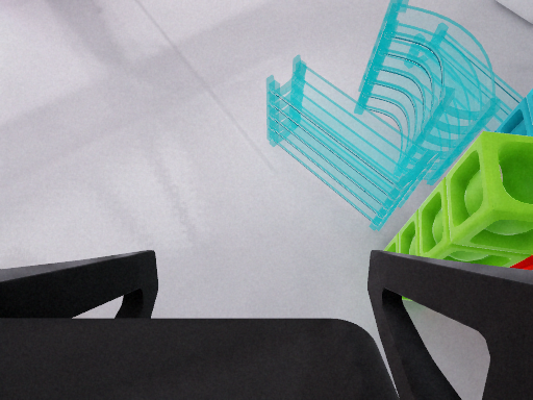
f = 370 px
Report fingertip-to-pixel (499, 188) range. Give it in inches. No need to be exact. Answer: 5
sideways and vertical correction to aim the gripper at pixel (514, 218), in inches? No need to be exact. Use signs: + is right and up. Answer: +4, +0
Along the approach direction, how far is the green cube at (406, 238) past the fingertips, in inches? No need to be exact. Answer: 6
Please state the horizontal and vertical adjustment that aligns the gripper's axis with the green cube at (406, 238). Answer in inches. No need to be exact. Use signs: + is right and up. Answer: +4, -2
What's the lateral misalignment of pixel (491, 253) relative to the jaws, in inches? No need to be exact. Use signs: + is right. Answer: +5
